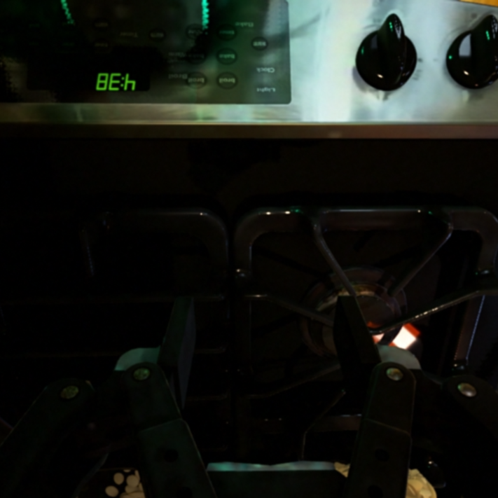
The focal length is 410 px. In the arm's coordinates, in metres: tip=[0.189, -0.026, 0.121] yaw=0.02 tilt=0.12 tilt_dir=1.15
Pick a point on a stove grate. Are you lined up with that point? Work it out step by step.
Stove grate: at (1, 341)
Where the gripper would land: (245, 187)
Error right in the image ≈ -0.209 m
Error up in the image ≈ -0.121 m
Image right, in the arm's axes = (cos(yaw), sin(yaw)) = (cos(0.02), sin(0.02)) = (1.000, 0.020)
Image up, in the arm's axes = (-sin(yaw), cos(yaw)) = (-0.020, 1.000)
Move = error right × image right + error up × image up = -0.209 × (1.000, 0.020) + (-0.121) × (-0.020, 1.000) = (-0.207, -0.125) m
Target = tip + move = (0.189, -0.026) + (-0.207, -0.125) = (-0.018, -0.151) m
Length of the move = √((-0.207)² + (-0.125)²) = 0.242 m
Lined up (within 0.02 m)? 0.242 ≥ 0.02, so no
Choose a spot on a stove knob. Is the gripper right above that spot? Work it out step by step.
Stove knob: at (379, 54)
Where the gripper would land: (245, 187)
Error right in the image ≈ 0.104 m
Error up in the image ≈ 0.100 m
Image right, in the arm's axes = (cos(yaw), sin(yaw)) = (cos(0.02), sin(0.02)) = (1.000, 0.020)
Image up, in the arm's axes = (-sin(yaw), cos(yaw)) = (-0.020, 1.000)
Move = error right × image right + error up × image up = 0.104 × (1.000, 0.020) + 0.100 × (-0.020, 1.000) = (0.102, 0.102) m
Target = tip + move = (0.189, -0.026) + (0.102, 0.102) = (0.291, 0.076) m
Length of the move = √(0.102² + 0.102²) = 0.144 m
Lined up (within 0.02 m)? 0.144 ≥ 0.02, so no
